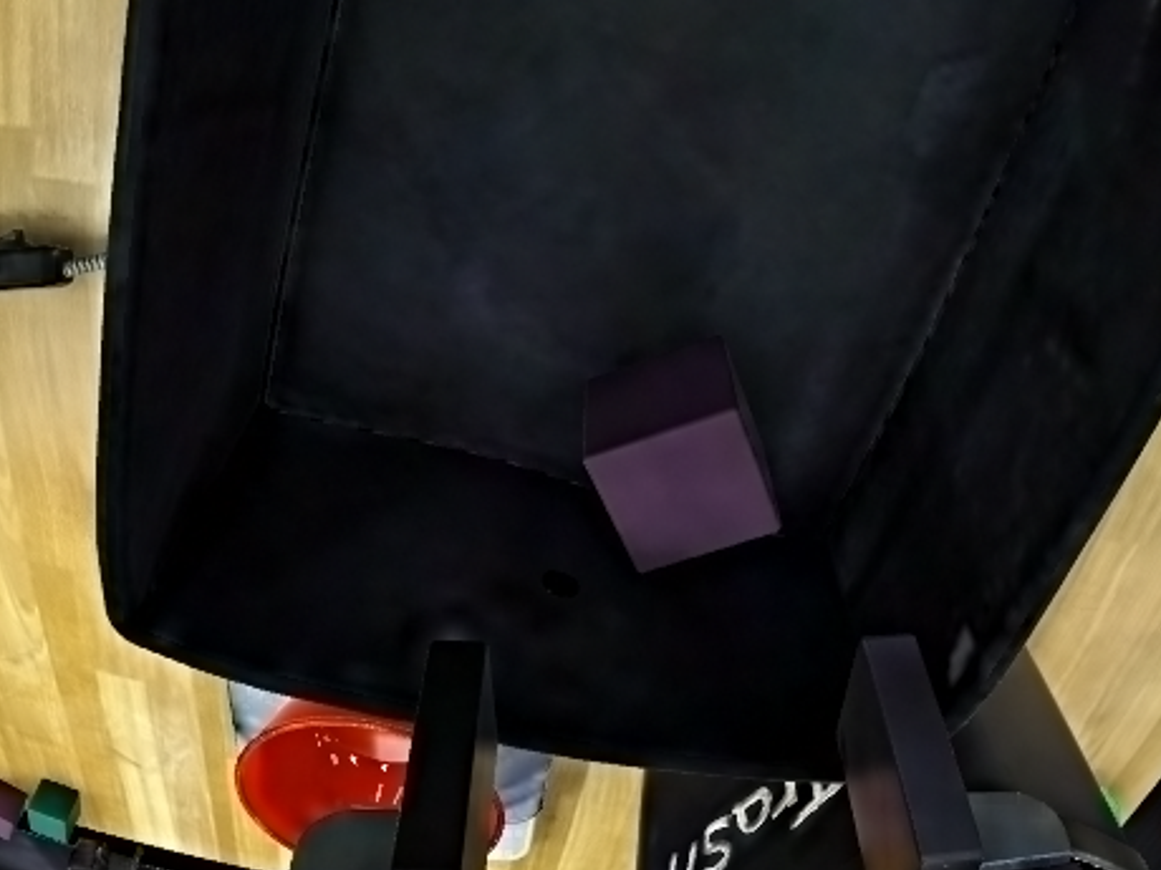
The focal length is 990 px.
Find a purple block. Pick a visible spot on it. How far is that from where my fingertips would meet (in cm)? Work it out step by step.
Where the fingertips would meet: pixel (671, 688), depth ≈ 13.1 cm
Purple block: pixel (685, 432), depth ≈ 15.0 cm
Ahead = object depth - fingertip depth = 15.0 - 13.1 = 1.9 cm
Right of the fingertips ≈ 0.3 cm
Down from the fingertips ≈ -3.4 cm
Straight-line distance = sqrt(ahead^2 + right^2 + down^2) = sqrt(1.9^2 + 0.3^2 + (-3.4)^2) = 3.9 cm
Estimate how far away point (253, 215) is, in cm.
14.6
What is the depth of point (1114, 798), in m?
0.474
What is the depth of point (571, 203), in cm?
15.9
